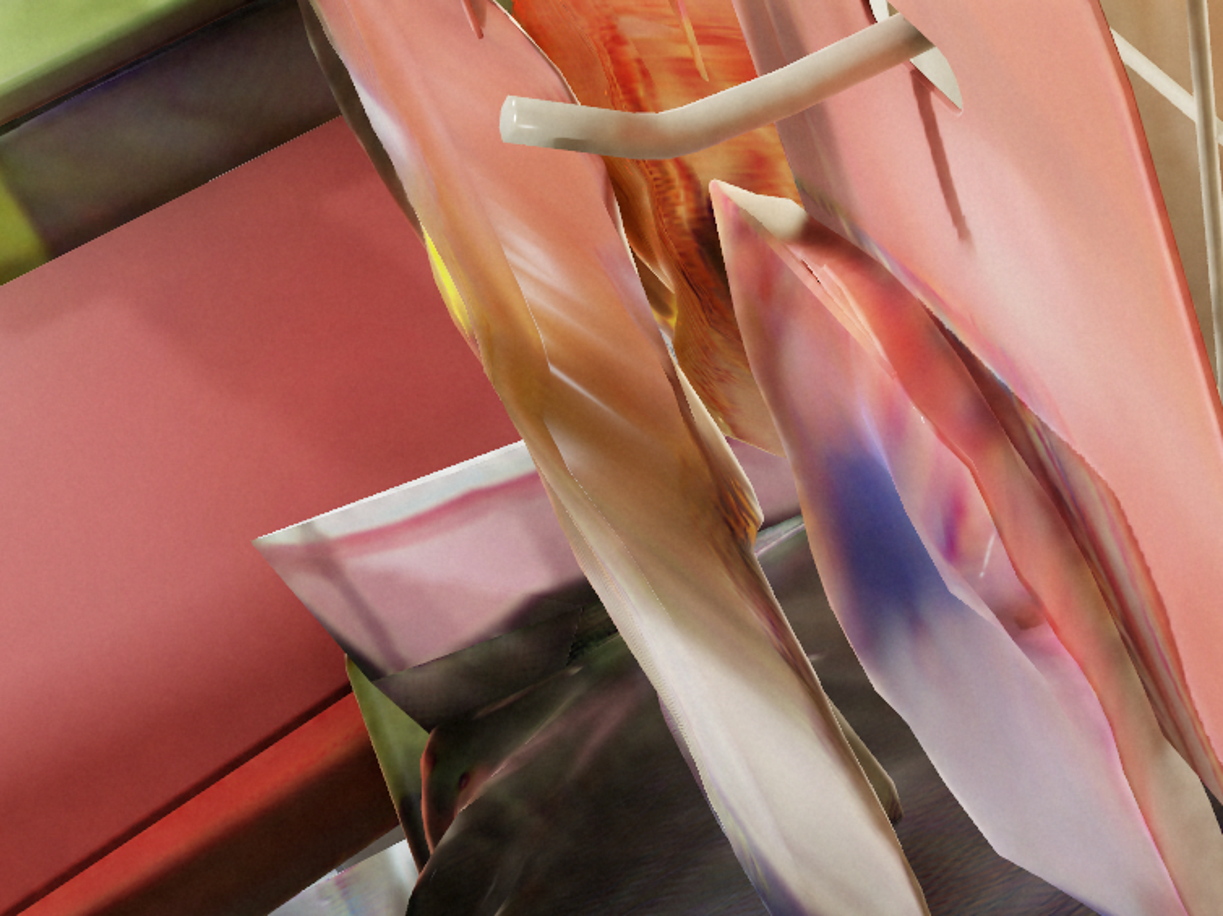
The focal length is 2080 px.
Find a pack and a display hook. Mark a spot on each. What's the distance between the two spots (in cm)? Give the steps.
Pack: at (659, 496), depth ≈ 22.8 cm
Display hook: at (709, 122), depth ≈ 15.1 cm
Difference in the image plane ≈ 2.3 cm
Depth difference = 22.8 − 15.1 = 7.7 cm
Total distance = √(difference in the image plane² + depth difference²) = √(2.3² + 7.7²) = 8.0 cm
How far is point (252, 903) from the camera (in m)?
0.536
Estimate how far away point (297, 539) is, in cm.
42.0
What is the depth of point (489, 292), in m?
0.226
